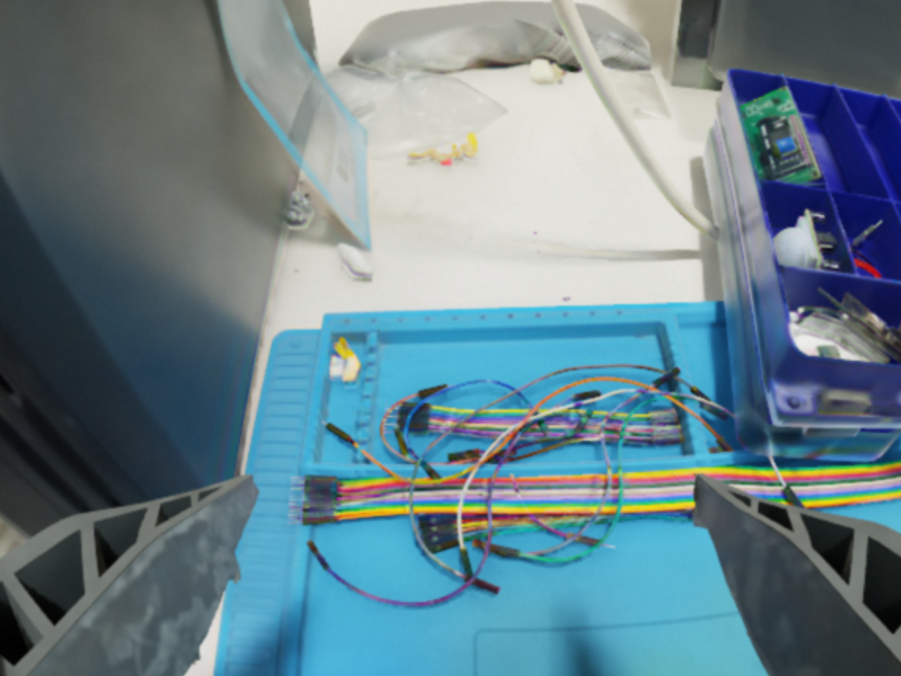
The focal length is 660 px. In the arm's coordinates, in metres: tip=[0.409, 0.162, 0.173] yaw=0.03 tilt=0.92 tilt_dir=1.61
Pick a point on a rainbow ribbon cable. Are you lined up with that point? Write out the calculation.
Rainbow ribbon cable: pixel (848, 483)
Spot straight below the gripper: (480, 641)
Error right in the image ~ 0.148 m
Error up in the image ~ 0.049 m
Image right, in the arm's axes = (cos(yaw), sin(yaw)) = (cos(0.03), sin(0.03)) = (1.000, 0.030)
Image up, in the arm's axes = (-sin(yaw), cos(yaw)) = (-0.030, 1.000)
Move = error right * image right + error up * image up = 0.148 * (1.000, 0.030) + 0.049 * (-0.030, 1.000) = (0.147, 0.053) m
Target = tip + move = (0.409, 0.162) + (0.147, 0.053) = (0.556, 0.215) m
Distance to move = sqrt(0.147**2 + 0.053**2) = 0.156 m
Lined up (within 0.02 m)? 0.156 >= 0.02, so no
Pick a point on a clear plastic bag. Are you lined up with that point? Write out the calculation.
Clear plastic bag: pixel (397, 110)
Spot straight below the gripper: (480, 641)
Error right in the image ~ -0.051 m
Error up in the image ~ 0.300 m
Image right, in the arm's axes = (cos(yaw), sin(yaw)) = (cos(0.03), sin(0.03)) = (1.000, 0.030)
Image up, in the arm's axes = (-sin(yaw), cos(yaw)) = (-0.030, 1.000)
Move = error right * image right + error up * image up = -0.051 * (1.000, 0.030) + 0.300 * (-0.030, 1.000) = (-0.060, 0.298) m
Target = tip + move = (0.409, 0.162) + (-0.060, 0.298) = (0.349, 0.460) m
Distance to move = sqrt((-0.060)**2 + 0.298**2) = 0.304 m
Lined up (within 0.02 m)? 0.304 >= 0.02, so no
